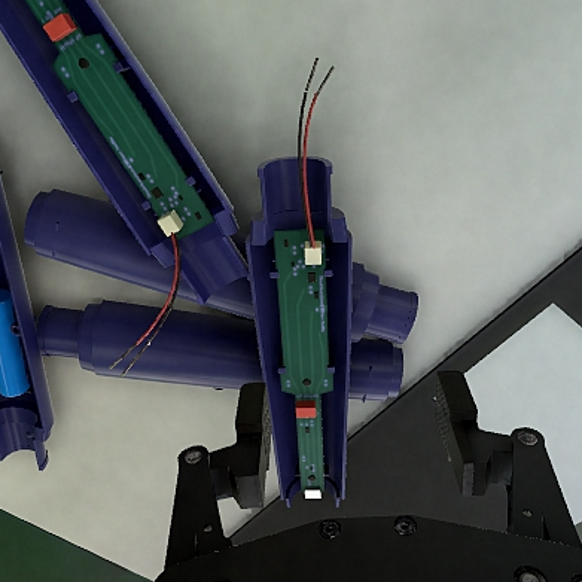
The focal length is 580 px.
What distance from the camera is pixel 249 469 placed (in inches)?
6.03

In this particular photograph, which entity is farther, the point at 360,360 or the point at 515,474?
the point at 360,360

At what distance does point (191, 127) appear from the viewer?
224 mm

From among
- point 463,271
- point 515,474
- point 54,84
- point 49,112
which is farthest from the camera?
point 463,271

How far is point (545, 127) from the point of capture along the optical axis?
218 mm

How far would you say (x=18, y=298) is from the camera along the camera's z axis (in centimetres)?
24.5

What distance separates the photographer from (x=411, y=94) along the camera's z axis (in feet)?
0.703

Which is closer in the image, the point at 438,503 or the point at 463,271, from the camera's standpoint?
the point at 463,271

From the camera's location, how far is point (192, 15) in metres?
0.203

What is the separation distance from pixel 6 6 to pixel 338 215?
13.5 cm

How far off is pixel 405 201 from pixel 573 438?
15.9 centimetres

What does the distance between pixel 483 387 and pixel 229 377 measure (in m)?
0.122

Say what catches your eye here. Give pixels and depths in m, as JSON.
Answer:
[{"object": "purple shell", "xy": [113, 93], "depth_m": 0.201}, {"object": "circuit board shell", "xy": [308, 356], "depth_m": 0.242}]

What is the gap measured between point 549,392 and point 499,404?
0.080 feet

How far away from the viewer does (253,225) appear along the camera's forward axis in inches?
8.15

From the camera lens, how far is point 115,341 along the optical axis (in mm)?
258

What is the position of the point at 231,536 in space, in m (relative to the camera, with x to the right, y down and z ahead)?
(-0.034, 0.142, 0.344)

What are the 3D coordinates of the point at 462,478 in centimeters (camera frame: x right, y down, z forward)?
(4.4, 4.8, 15.2)
